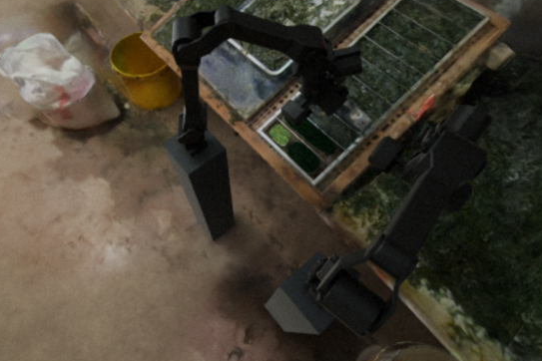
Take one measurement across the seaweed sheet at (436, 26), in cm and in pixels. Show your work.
Real span ≈ 21.9 cm
Edge pixels: (398, 4), (460, 40)
Apparent span = sqrt((460 - 398)^2 + (40 - 4)^2) = 72 px
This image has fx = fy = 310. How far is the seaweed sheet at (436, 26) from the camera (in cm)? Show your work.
Distance = focal length * real span / apparent span = 310 * 21.9 / 72 = 94.3 cm
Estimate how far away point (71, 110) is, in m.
1.672
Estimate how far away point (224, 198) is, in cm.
124.6
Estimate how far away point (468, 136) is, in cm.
46.9
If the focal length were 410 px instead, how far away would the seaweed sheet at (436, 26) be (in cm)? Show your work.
Distance = focal length * real span / apparent span = 410 * 21.9 / 72 = 124.7 cm
